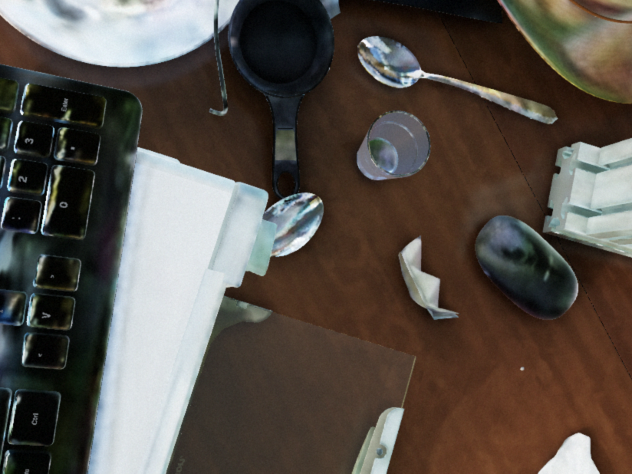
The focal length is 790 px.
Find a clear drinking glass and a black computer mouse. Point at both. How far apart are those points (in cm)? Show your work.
Clear drinking glass: pixel (393, 156), depth ≈ 66.5 cm
Black computer mouse: pixel (506, 254), depth ≈ 66.1 cm
Difference in the image plane ≈ 12.5 cm
Depth difference = 66.5 - 66.1 = 0.4 cm
Total distance = √(difference in the image plane² + depth difference²) = √(12.5² + 0.4²) = 12.5 cm
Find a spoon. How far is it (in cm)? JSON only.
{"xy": [378, 54], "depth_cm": 67.2}
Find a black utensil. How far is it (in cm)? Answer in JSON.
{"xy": [273, 44], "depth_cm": 64.3}
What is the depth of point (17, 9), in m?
0.578
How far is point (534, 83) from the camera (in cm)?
71.8
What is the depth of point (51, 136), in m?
0.391
